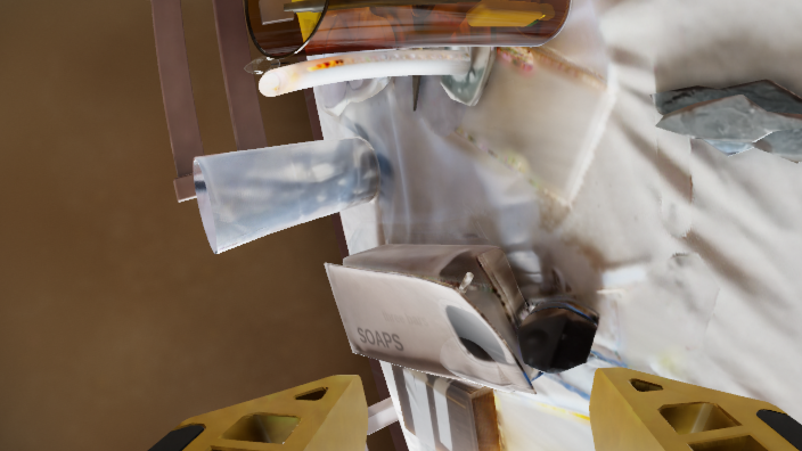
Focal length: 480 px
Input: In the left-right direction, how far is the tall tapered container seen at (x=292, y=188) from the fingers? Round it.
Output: left: 0.18 meters
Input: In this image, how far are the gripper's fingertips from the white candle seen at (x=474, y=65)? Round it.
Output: 0.32 meters
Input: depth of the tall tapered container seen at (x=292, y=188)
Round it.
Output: 0.47 meters
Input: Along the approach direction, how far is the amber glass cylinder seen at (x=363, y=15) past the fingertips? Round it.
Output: 0.16 meters
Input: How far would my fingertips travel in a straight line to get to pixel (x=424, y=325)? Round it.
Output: 0.33 meters
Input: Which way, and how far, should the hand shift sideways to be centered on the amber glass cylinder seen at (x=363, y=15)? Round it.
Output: left: 0.05 meters
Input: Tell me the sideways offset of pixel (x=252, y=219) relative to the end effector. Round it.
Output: left: 0.21 meters
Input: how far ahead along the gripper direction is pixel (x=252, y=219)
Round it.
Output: 0.34 meters
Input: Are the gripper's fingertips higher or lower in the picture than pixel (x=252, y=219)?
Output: lower
